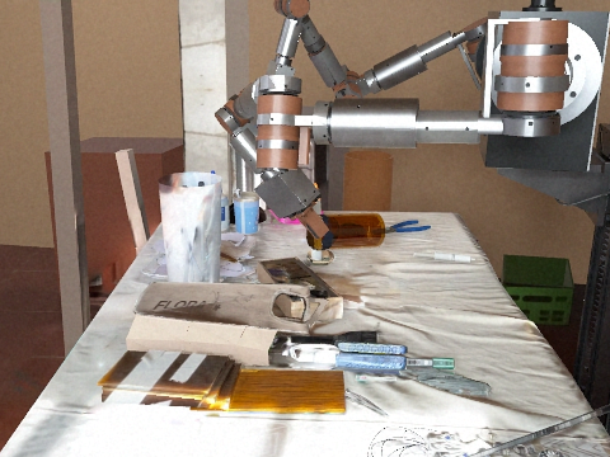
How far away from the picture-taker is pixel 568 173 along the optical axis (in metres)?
1.352

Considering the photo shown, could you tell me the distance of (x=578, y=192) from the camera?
136.0 cm

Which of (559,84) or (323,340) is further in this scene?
(323,340)

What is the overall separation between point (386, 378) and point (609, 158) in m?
0.665

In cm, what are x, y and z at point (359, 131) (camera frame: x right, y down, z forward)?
(7.8, -14.1, 100.8)

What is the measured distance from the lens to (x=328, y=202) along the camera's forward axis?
299.3cm

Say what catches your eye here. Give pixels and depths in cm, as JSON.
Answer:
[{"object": "flat orange-brown rectangular slab", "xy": [271, 385], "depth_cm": 103.0}, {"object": "translucent plastic container", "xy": [195, 249], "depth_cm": 122.0}, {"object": "amber glass container", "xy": [355, 229], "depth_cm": 142.0}, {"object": "paper templates", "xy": [244, 251], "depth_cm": 153.1}, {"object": "long beige container", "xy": [239, 307], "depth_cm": 112.5}]

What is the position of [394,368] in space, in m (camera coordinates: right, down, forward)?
(0.140, 0.219, 1.087)

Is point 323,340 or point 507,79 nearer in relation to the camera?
point 507,79

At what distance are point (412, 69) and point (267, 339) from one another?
0.978 m

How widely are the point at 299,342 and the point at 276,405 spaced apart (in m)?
0.201

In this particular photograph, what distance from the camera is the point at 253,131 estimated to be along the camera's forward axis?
2.910 metres

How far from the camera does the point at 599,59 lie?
3.665 ft

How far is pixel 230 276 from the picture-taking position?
139.6 centimetres

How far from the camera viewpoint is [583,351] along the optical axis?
5.164ft

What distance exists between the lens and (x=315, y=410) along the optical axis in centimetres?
96.9

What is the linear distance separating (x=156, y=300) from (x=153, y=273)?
287 millimetres

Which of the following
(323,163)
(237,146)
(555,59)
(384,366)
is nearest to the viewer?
(555,59)
